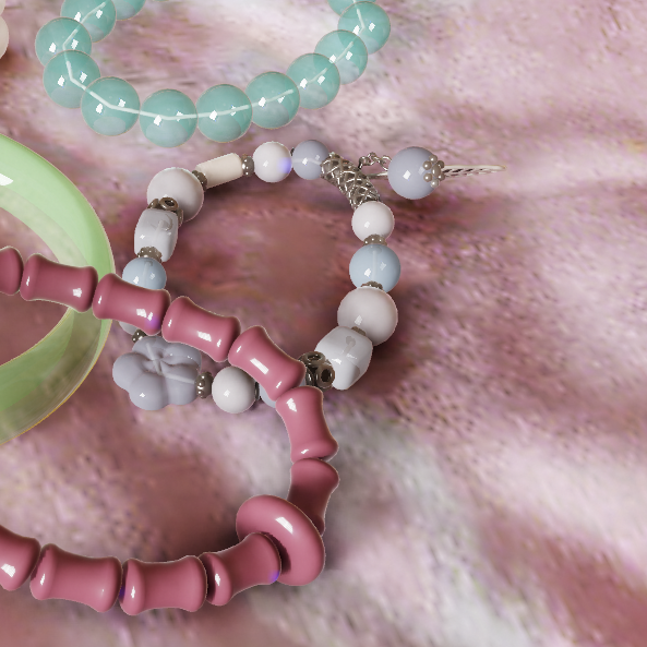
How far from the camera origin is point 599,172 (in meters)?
0.27

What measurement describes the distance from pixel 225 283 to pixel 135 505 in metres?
0.05

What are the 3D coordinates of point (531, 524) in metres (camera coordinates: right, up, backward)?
(0.031, -0.030, -0.205)

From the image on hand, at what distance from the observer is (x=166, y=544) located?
0.19m

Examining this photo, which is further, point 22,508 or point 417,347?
point 417,347

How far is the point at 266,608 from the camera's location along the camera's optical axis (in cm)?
18.7

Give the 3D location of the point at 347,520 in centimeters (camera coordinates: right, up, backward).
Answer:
(0.3, -2.9, -20.0)

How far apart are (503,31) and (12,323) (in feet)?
0.44

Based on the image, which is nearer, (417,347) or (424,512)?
(424,512)

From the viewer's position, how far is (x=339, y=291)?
23.4 cm

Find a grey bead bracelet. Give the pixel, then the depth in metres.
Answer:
(374, 271), 0.230 metres

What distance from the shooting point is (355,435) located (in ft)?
0.69

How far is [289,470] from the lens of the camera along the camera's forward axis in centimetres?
20.4

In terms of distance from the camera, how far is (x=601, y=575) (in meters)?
0.20

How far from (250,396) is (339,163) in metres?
0.06

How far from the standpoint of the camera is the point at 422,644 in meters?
0.19

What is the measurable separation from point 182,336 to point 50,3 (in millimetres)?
110

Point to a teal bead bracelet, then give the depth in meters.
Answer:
[352, 45], 0.274 meters
